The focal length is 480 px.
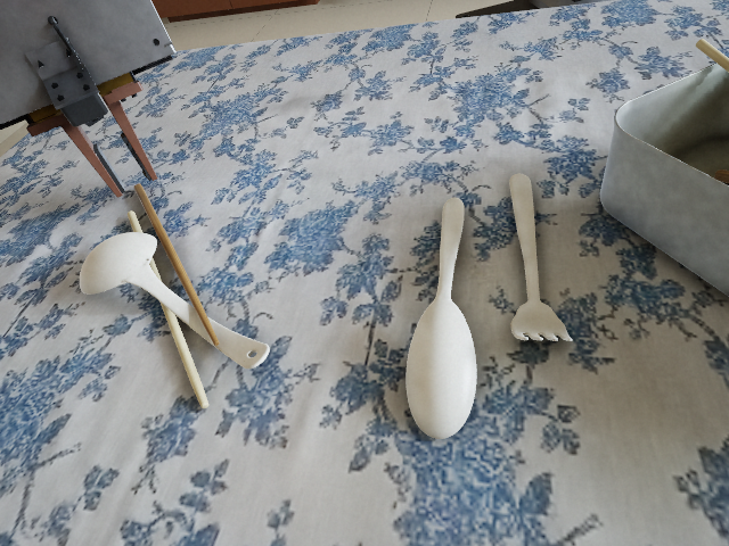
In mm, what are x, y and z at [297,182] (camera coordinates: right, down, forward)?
(-51, -70, 371)

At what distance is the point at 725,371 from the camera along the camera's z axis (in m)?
0.212

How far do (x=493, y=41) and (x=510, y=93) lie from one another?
11.3cm

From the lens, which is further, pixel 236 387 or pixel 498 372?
pixel 236 387

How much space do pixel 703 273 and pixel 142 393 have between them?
296mm

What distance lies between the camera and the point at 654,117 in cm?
28.3

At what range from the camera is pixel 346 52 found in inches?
20.79

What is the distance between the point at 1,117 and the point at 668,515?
413 millimetres

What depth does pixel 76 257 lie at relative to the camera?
0.354m

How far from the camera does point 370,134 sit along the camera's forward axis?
1.315 ft

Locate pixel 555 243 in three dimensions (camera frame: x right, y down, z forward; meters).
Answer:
(0.112, -0.017, 0.282)

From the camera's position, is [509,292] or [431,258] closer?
[509,292]

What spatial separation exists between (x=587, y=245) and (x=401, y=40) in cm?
35.5

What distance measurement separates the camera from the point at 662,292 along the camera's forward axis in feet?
0.805

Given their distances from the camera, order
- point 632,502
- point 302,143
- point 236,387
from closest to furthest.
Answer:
point 632,502 → point 236,387 → point 302,143

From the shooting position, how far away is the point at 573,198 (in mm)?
305

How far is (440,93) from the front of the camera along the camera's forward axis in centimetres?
42.6

